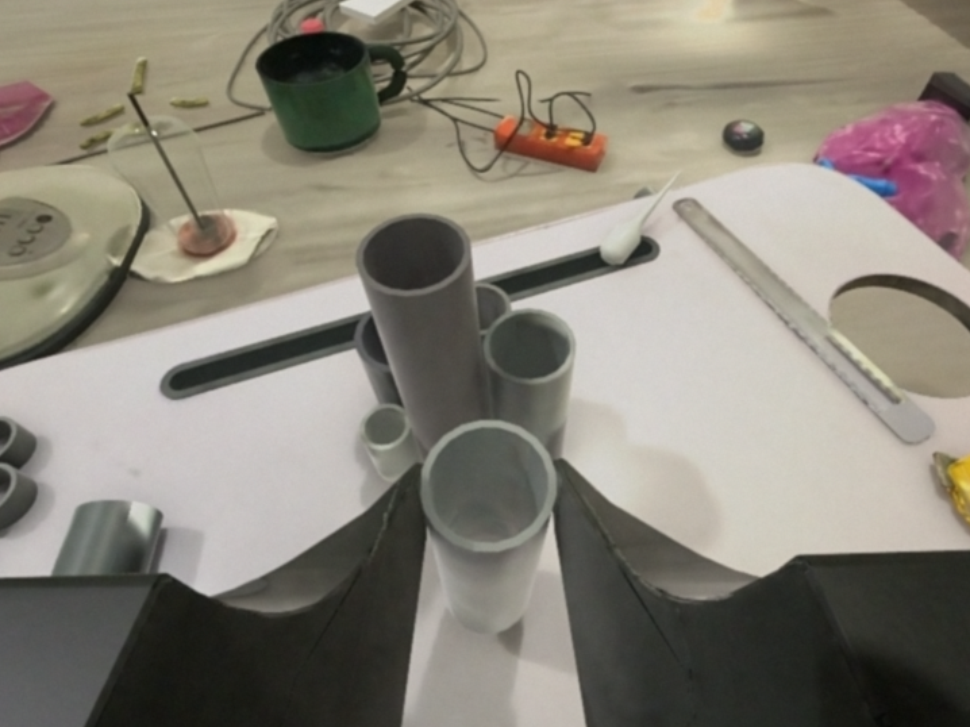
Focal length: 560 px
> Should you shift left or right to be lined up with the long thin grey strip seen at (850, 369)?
right
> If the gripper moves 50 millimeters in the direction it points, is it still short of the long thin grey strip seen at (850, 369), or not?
yes
